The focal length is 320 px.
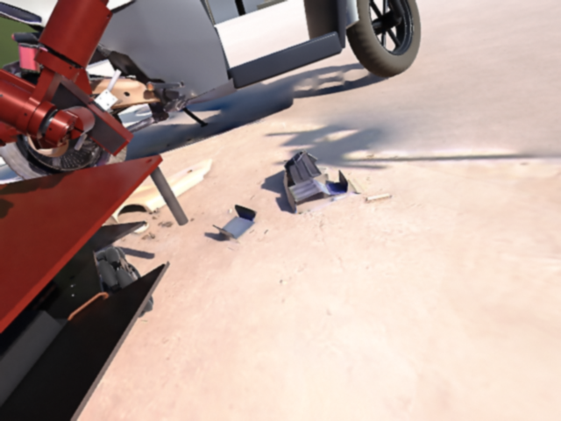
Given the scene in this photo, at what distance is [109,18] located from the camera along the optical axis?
1.483ft

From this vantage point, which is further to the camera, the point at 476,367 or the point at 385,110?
the point at 385,110

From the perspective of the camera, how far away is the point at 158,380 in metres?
0.497

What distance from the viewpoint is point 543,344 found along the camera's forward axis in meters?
0.384

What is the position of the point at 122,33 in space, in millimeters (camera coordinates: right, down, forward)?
(-474, -529, 948)

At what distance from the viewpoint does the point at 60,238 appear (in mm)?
394

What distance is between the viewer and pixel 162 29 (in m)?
0.973

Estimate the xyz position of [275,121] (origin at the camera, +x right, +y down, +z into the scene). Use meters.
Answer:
(-0.019, -0.354, 1.261)

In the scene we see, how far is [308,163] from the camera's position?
0.796 m

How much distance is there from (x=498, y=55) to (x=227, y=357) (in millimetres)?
1342

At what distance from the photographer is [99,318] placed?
1.502 feet

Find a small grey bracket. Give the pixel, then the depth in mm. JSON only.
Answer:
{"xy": [234, 231], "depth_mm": 752}

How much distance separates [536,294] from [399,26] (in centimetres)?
125.8

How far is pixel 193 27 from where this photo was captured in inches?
39.41

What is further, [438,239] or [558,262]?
[438,239]

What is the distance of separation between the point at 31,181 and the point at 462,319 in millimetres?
786

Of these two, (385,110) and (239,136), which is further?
(239,136)

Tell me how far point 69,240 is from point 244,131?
3.180 ft
